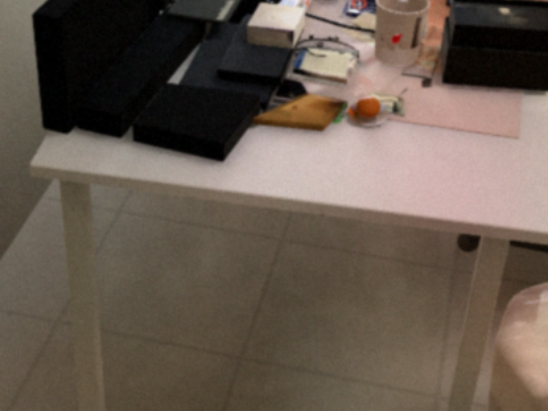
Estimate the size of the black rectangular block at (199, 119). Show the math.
Real size ≈ 15.6 cm
Edge pixels: (145, 107), (246, 130)
Apparent size = √((246 - 145)² + (130 - 107)²) = 104 px
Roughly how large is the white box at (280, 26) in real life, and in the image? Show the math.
Real size ≈ 9.4 cm
Edge pixels: (249, 22), (303, 29)
Apparent size = √((303 - 249)² + (29 - 22)²) = 54 px
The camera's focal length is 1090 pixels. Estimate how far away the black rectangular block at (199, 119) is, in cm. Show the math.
Distance = focal length · real size / apparent size = 1090 · 15.6 / 104 = 163.5 cm
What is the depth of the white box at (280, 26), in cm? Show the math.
Distance = focal length · real size / apparent size = 1090 · 9.4 / 54 = 189.7 cm
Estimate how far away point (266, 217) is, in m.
2.620
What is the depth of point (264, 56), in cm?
176.2
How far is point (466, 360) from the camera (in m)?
1.673
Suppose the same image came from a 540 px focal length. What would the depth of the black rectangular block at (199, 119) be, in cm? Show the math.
Distance = focal length · real size / apparent size = 540 · 15.6 / 104 = 81.0 cm
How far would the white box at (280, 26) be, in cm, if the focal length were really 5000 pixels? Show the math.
Distance = focal length · real size / apparent size = 5000 · 9.4 / 54 = 870.4 cm
